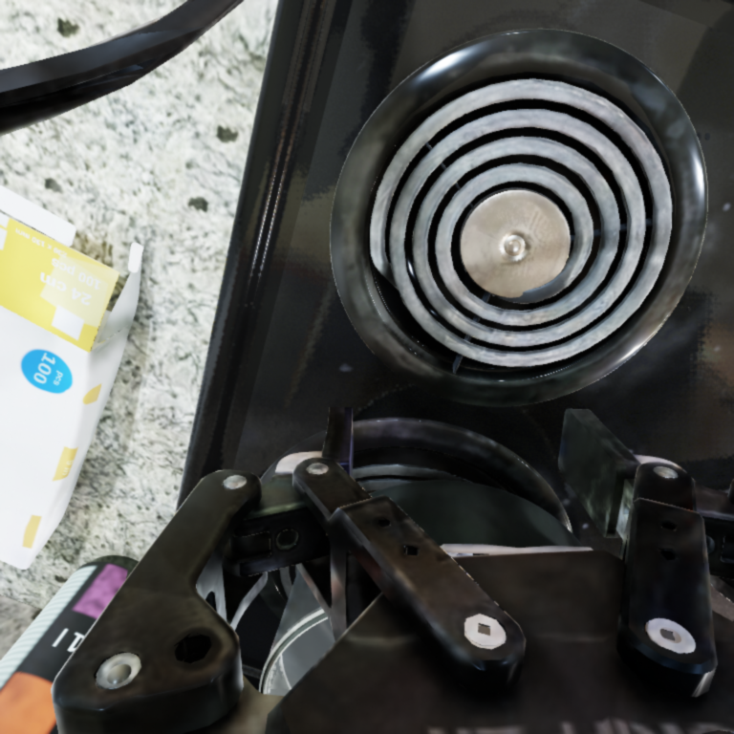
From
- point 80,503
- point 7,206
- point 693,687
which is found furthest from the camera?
point 80,503

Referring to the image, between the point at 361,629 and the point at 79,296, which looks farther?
the point at 79,296

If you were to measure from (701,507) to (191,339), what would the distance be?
340 mm

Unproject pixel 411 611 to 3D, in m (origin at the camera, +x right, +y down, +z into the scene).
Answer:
(0.007, 0.036, 0.076)

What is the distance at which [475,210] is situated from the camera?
0.257 metres

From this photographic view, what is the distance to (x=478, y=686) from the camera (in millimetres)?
67

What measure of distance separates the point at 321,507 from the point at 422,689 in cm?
4.2

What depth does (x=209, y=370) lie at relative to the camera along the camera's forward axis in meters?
0.320

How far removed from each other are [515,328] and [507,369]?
0.031 meters

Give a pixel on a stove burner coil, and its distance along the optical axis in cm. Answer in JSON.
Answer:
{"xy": [514, 269], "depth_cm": 26.6}

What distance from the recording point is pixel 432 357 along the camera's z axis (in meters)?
0.306

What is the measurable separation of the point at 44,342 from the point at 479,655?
36.6cm

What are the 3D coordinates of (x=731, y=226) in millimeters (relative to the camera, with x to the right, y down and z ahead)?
(183, -70, 256)

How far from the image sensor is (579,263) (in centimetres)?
25.8

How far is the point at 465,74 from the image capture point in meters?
0.239

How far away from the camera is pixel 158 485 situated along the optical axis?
444 millimetres

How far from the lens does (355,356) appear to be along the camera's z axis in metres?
0.311

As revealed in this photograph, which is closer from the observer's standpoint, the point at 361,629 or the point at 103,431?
the point at 361,629
